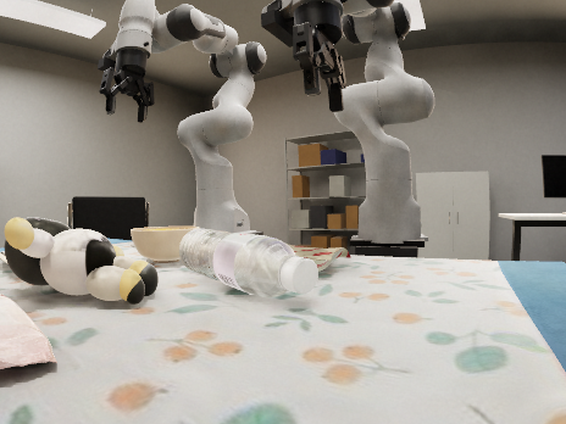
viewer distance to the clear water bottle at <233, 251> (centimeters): 30
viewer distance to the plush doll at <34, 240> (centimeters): 21
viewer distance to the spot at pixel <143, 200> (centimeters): 160
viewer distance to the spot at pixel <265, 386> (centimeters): 13
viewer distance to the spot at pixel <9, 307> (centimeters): 16
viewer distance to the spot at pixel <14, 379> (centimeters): 10
